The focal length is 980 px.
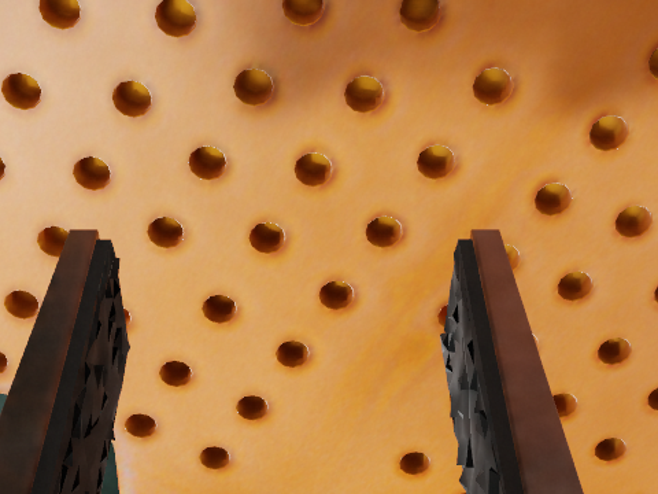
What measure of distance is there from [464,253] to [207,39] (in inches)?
2.81

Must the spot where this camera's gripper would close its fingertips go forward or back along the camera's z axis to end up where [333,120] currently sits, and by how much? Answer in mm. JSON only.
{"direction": "forward", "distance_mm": 43}

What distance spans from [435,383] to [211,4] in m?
0.101

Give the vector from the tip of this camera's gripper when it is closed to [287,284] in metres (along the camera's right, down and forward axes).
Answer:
(-0.002, 0.001, 0.063)

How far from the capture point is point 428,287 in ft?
0.692

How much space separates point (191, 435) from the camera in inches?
9.19

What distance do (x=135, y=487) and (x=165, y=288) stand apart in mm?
62

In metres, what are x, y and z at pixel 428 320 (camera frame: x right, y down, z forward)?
(0.022, 0.016, 0.216)

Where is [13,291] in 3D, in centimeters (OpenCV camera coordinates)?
(-7.1, 1.0, 21.7)

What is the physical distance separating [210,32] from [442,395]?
3.95 inches

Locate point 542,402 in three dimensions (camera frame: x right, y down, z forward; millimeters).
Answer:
(25, 18, 115)

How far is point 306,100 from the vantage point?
0.614ft

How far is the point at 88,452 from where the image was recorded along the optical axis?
12.3 centimetres

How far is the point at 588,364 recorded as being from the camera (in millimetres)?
223

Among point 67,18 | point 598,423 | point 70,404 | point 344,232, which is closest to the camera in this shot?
point 70,404

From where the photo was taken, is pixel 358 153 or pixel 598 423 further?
pixel 598 423

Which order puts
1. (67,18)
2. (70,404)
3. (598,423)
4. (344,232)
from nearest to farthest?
1. (70,404)
2. (67,18)
3. (344,232)
4. (598,423)

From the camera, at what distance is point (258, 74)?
19.1cm

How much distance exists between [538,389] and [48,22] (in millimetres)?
114

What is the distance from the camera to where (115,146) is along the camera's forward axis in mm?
192

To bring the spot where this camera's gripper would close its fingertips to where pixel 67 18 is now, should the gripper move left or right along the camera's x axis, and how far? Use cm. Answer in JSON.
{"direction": "left", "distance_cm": 4.3}

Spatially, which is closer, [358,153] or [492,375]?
[492,375]

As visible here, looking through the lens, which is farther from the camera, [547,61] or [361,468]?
[361,468]

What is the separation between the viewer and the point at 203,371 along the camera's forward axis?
8.77 inches

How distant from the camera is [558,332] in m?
0.218

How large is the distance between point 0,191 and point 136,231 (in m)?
0.028

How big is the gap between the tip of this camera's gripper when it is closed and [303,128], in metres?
0.053
